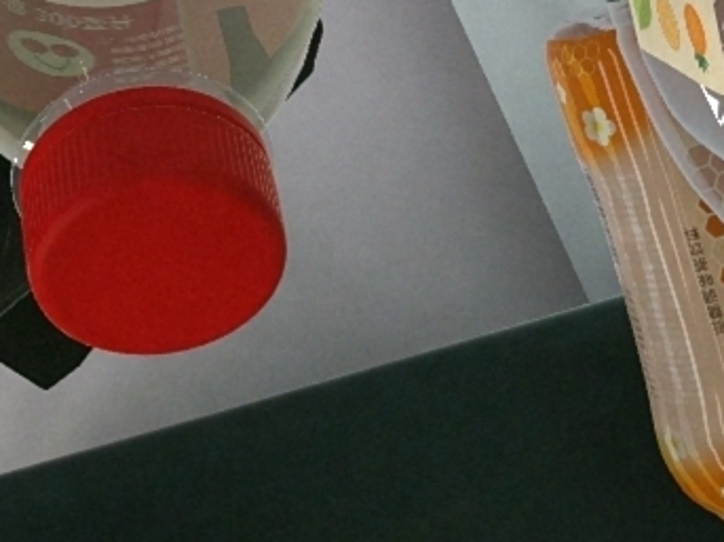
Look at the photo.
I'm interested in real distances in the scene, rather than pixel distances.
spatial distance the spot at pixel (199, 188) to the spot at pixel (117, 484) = 42.1 cm
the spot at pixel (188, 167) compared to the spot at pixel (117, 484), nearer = The spot at pixel (188, 167)
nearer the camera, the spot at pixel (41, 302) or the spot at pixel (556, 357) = The spot at pixel (41, 302)
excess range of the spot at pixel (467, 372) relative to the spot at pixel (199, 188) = 43.7 cm
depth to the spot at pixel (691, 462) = 54.7 cm
